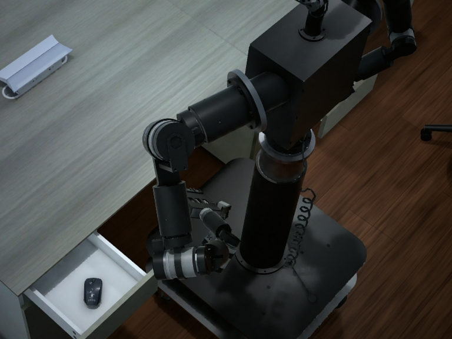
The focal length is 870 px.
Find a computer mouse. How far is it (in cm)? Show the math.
Pixel: (89, 299)
Edge pixels: (92, 277), (92, 306)
Size in the image = 306 − 277 = 29 px
True size ≈ 9.4 cm
Distance = focal length × true size / size in the image = 870 × 9.4 / 29 = 282.0 cm
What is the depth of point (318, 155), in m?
3.828
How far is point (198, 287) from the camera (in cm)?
295.5
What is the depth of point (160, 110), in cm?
296.8
